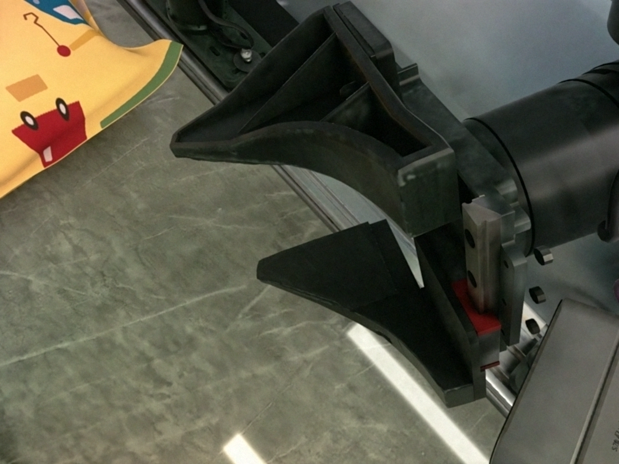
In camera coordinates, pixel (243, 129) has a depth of 14.9 cm.
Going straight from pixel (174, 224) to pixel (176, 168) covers 6.2 cm.
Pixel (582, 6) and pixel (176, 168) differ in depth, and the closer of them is pixel (176, 168).
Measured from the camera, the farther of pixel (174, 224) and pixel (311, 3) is pixel (311, 3).
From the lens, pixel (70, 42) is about 33.5 cm away.
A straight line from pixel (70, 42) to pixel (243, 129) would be 28.1 cm long.
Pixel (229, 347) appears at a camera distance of 37.5 cm.
